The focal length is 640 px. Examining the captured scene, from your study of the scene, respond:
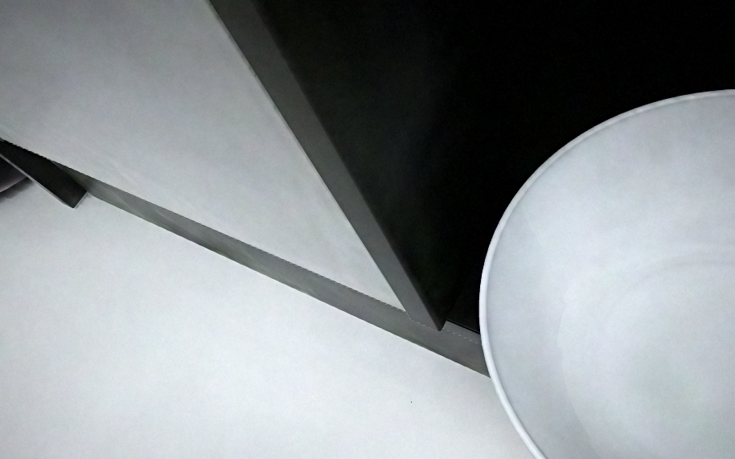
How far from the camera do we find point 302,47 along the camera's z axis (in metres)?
0.11

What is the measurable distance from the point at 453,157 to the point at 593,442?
3.36 inches

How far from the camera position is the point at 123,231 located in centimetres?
39.6

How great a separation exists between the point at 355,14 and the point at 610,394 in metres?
0.13

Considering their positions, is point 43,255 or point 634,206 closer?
point 634,206

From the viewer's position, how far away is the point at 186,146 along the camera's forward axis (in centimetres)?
18.2

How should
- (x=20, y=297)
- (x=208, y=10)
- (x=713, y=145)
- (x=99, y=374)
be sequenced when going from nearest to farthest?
(x=208, y=10) < (x=713, y=145) < (x=99, y=374) < (x=20, y=297)

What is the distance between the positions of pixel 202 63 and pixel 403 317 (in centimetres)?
16.1

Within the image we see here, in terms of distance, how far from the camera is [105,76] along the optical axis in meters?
0.17

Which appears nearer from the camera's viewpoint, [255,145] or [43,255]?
[255,145]

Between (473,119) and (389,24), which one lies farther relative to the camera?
(473,119)

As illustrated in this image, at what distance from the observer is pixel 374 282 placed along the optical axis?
0.663 ft

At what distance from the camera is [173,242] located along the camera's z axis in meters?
0.38

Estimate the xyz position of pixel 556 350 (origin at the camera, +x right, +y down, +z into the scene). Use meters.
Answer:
(0.055, 0.035, 0.185)

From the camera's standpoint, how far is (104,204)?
1.358 feet

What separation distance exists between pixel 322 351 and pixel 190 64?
0.20 m

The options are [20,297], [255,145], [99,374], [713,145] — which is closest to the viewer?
[255,145]

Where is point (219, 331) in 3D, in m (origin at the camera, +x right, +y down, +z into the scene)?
(-0.077, 0.053, 0.336)

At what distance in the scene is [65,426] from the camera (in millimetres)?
335

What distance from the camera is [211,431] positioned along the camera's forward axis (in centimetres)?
30.8

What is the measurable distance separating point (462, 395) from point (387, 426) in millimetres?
36

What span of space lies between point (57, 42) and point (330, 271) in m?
0.10

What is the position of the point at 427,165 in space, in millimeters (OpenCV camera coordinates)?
(15, -16, 164)
